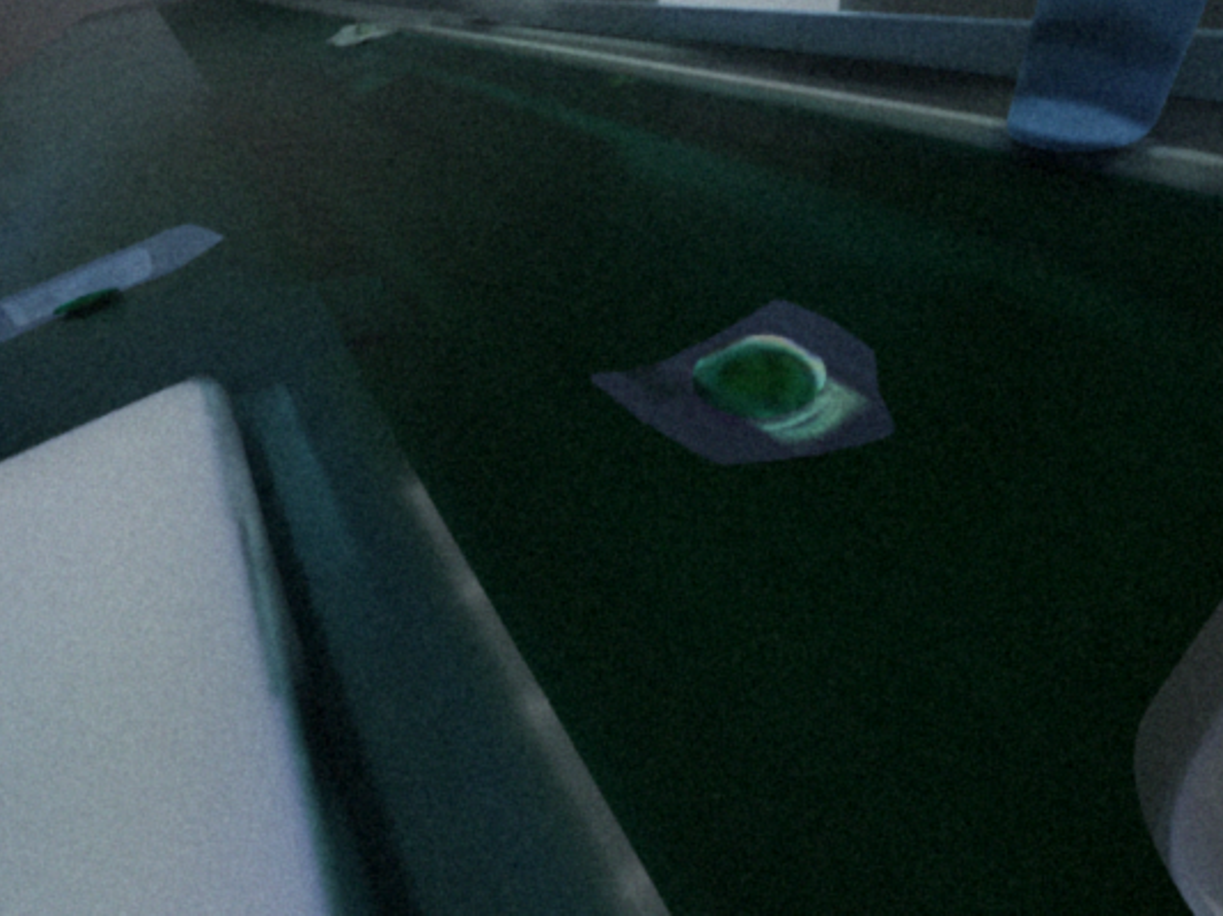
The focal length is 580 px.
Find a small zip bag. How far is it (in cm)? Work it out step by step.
Pixel: (815, 396)
Opposite edges: (638, 424), (876, 360)
Apparent size = √((876 − 638)² + (424 − 360)²) = 246 px
True size ≈ 7.4 cm
Depth = focal length × true size / apparent size = 580 × 7.4 / 246 = 17.4 cm
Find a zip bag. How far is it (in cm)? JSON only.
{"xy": [120, 267], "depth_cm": 32.3}
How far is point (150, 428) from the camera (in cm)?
17.3
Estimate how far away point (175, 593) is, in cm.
12.6
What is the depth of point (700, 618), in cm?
12.6
